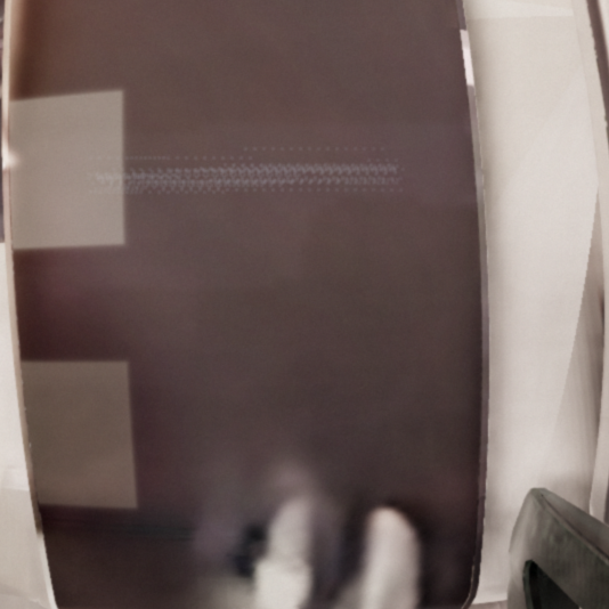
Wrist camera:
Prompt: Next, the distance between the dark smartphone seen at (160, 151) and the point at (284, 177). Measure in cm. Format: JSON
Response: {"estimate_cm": 1.9}

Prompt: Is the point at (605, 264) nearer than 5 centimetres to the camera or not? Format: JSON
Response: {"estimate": false}

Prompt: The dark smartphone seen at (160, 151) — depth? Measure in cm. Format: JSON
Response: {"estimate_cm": 8.8}

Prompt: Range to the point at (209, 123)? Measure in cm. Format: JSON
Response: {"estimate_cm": 8.8}

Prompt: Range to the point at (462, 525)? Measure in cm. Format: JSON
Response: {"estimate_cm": 9.5}

